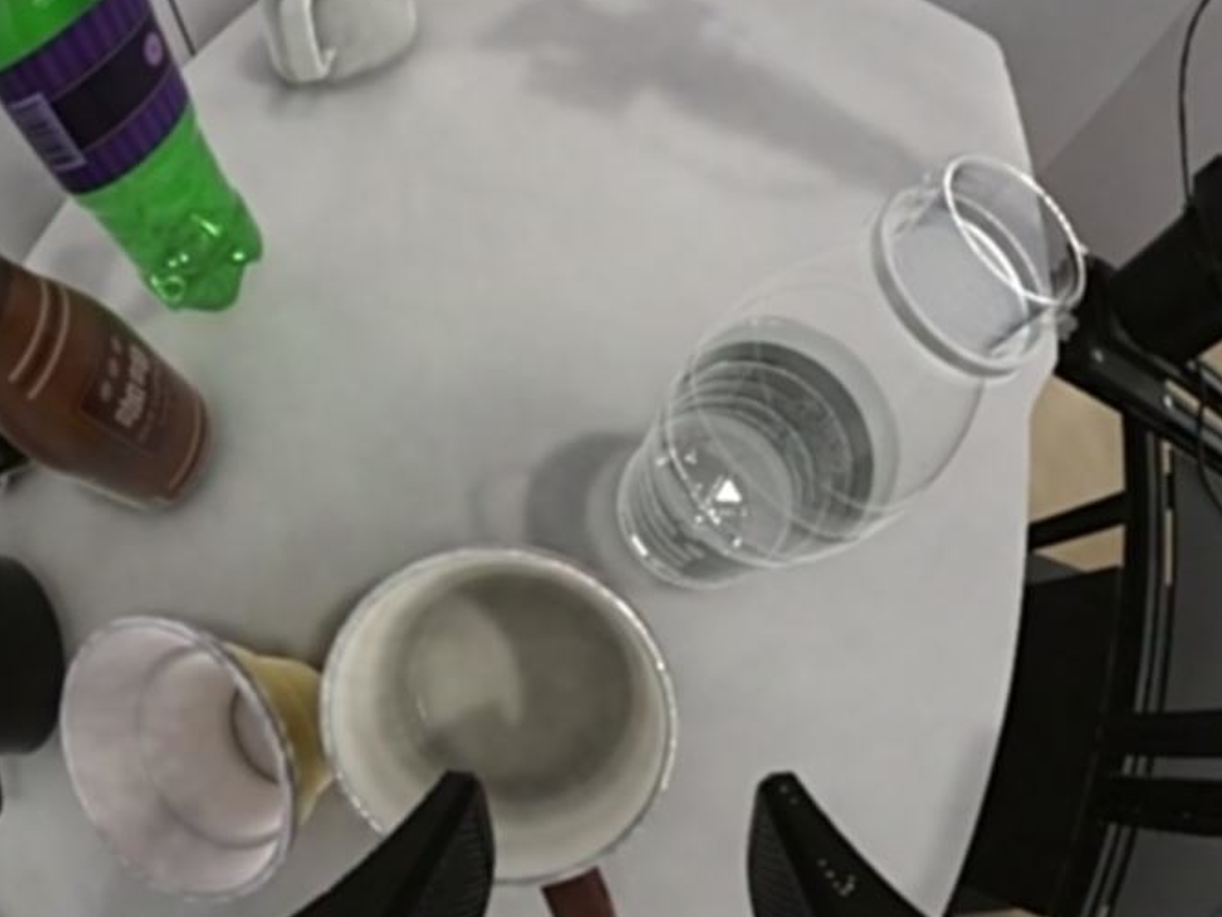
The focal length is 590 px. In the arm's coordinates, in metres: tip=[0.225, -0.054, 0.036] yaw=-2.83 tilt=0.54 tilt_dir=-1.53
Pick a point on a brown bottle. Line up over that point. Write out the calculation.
Brown bottle: at (8, 339)
Going straight down, the gripper lands at: (577, 714)
Offset right in the picture ≈ -0.161 m
Offset up in the picture ≈ 0.079 m
Picture right, in the arm's axes = (cos(yaw), sin(yaw)) = (cos(-2.83), sin(-2.83)) = (-0.952, -0.307)
Picture up, in the arm's axes = (-sin(yaw), cos(yaw)) = (0.307, -0.952)
Move = offset right × picture right + offset up × picture up = -0.161 × (-0.952, -0.307) + 0.079 × (0.307, -0.952) = (0.178, -0.026) m
New position = tip + move = (0.225, -0.054) + (0.178, -0.026) = (0.403, -0.080) m
Length of the move = √(0.178² + (-0.026)²) = 0.180 m
Already lined up (within 0.02 m)? 0.180 ≥ 0.02, so no
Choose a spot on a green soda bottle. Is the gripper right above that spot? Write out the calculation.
Green soda bottle: at (140, 164)
Going straight down, the gripper lands at: (577, 714)
Offset right in the picture ≈ -0.158 m
Offset up in the picture ≈ 0.153 m
Picture right, in the arm's axes = (cos(yaw), sin(yaw)) = (cos(-2.83), sin(-2.83)) = (-0.952, -0.307)
Picture up, in the arm's axes = (-sin(yaw), cos(yaw)) = (0.307, -0.952)
Move = offset right × picture right + offset up × picture up = -0.158 × (-0.952, -0.307) + 0.153 × (0.307, -0.952) = (0.197, -0.097) m
New position = tip + move = (0.225, -0.054) + (0.197, -0.097) = (0.422, -0.151) m
Length of the move = √(0.197² + (-0.097)²) = 0.220 m
Lined up (within 0.02 m)? 0.220 ≥ 0.02, so no
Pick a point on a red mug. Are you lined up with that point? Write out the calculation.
Red mug: at (458, 684)
Going straight down, the gripper lands at: (577, 714)
Offset right in the picture ≈ -0.041 m
Offset up in the picture ≈ 0.009 m
Picture right, in the arm's axes = (cos(yaw), sin(yaw)) = (cos(-2.83), sin(-2.83)) = (-0.952, -0.307)
Picture up, in the arm's axes = (-sin(yaw), cos(yaw)) = (0.307, -0.952)
Move = offset right × picture right + offset up × picture up = -0.041 × (-0.952, -0.307) + 0.009 × (0.307, -0.952) = (0.042, 0.004) m
New position = tip + move = (0.225, -0.054) + (0.042, 0.004) = (0.267, -0.050) m
Length of the move = √(0.042² + 0.004²) = 0.042 m
Lined up (within 0.02 m)? 0.042 ≥ 0.02, so no
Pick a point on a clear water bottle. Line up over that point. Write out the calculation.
Clear water bottle: at (748, 427)
Going straight down, the gripper lands at: (577, 714)
Offset right in the picture ≈ 0.021 m
Offset up in the picture ≈ 0.065 m
Picture right, in the arm's axes = (cos(yaw), sin(yaw)) = (cos(-2.83), sin(-2.83)) = (-0.952, -0.307)
Picture up, in the arm's axes = (-sin(yaw), cos(yaw)) = (0.307, -0.952)
Move = offset right × picture right + offset up × picture up = 0.021 × (-0.952, -0.307) + 0.065 × (0.307, -0.952) = (0.000, -0.068) m
New position = tip + move = (0.225, -0.054) + (0.000, -0.068) = (0.225, -0.122) m
Length of the move = √(0.000² + (-0.068)²) = 0.068 m
Already lined up (within 0.02 m)? 0.068 ≥ 0.02, so no
